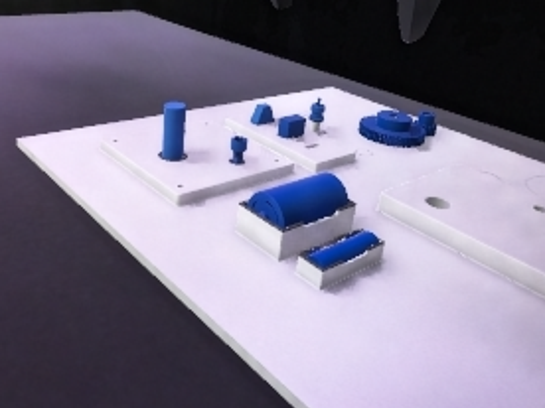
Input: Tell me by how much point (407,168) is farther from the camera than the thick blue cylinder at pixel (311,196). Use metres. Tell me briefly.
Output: It's 0.136 m deeper.
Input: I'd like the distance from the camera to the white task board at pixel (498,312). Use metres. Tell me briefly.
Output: It's about 0.312 m away.
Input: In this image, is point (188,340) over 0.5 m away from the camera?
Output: No.
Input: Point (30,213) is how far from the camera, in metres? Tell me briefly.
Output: About 0.349 m from the camera.
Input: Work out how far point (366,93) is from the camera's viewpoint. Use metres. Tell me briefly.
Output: Its depth is about 0.695 m.
